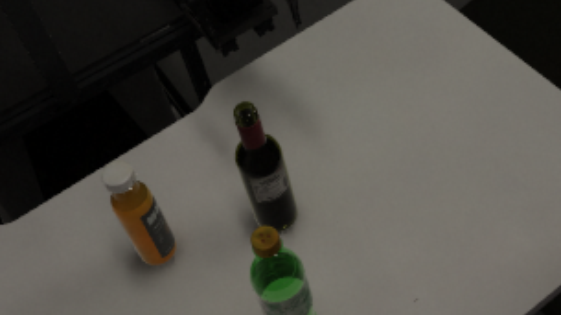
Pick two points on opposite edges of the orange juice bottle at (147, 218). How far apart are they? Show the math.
Real size ≈ 5.0 cm
Endpoints: (125, 230), (161, 212)
Apparent size = sqrt((161 - 125)^2 + (230 - 212)^2) = 40 px
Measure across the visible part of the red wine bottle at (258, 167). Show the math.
Real size ≈ 6.0 cm
Endpoints: (239, 174), (284, 159)
Apparent size = sqrt((284 - 239)^2 + (174 - 159)^2) = 47 px
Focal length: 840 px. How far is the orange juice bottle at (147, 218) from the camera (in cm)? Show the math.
Depth = focal length * real size / apparent size = 840 * 5.0 / 40 = 105.0 cm
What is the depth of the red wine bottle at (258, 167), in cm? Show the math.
Depth = focal length * real size / apparent size = 840 * 6.0 / 47 = 107.2 cm
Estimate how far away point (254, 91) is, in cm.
132.8
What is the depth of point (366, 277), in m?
1.105
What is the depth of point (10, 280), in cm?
115.7
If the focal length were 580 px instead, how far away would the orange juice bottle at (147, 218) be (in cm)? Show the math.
Depth = focal length * real size / apparent size = 580 * 5.0 / 40 = 72.5 cm
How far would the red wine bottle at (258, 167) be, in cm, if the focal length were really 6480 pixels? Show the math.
Depth = focal length * real size / apparent size = 6480 * 6.0 / 47 = 827.2 cm
